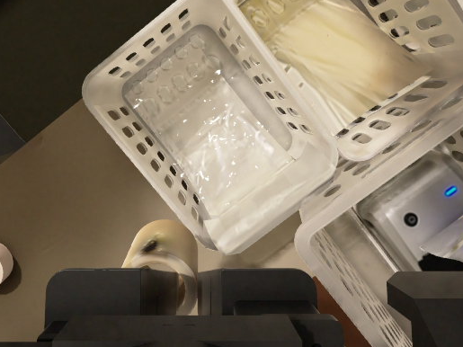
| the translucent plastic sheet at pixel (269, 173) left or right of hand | right |
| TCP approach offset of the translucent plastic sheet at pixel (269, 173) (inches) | 3.0 |
